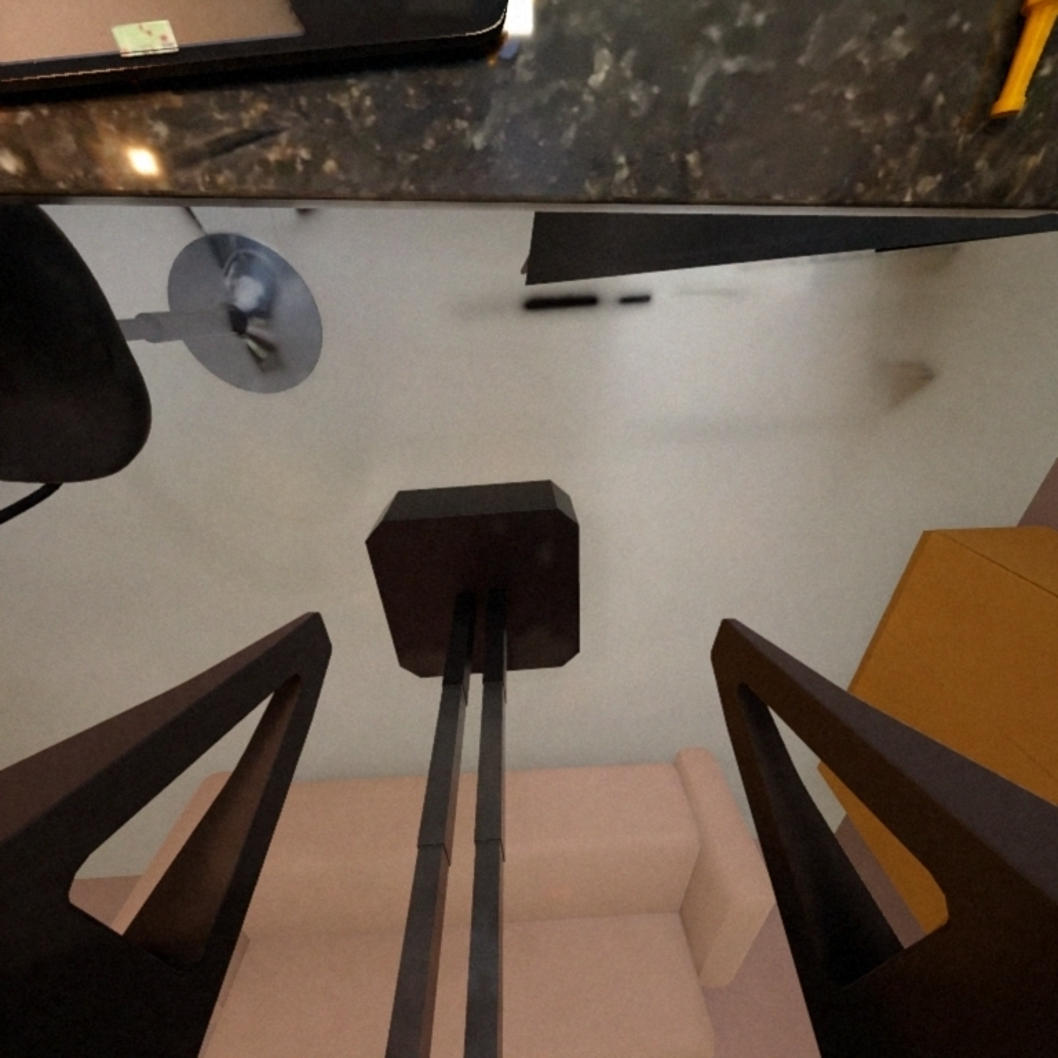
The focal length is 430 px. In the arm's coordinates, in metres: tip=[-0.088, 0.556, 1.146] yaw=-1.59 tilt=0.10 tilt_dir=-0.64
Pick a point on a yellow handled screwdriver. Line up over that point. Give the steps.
Yellow handled screwdriver: pixel (1046, 17)
Spot straight below the gripper: (507, 328)
Error right in the picture ≈ 0.254 m
Error up in the picture ≈ 0.193 m
Picture right, in the arm's axes = (cos(yaw), sin(yaw)) = (cos(-1.59), sin(-1.59)) = (-0.019, -1.000)
Picture up, in the arm's axes = (-sin(yaw), cos(yaw)) = (1.000, -0.019)
Move = error right × picture right + error up × picture up = 0.254 × (-0.019, -1.000) + 0.193 × (1.000, -0.019) = (0.188, -0.258) m
Target = tip + move = (-0.088, 0.556) + (0.188, -0.258) = (0.100, 0.298) m
Distance to move = √(0.188² + (-0.258)²) = 0.319 m
Lined up already (within 0.02 m)? 0.319 ≥ 0.02, so no
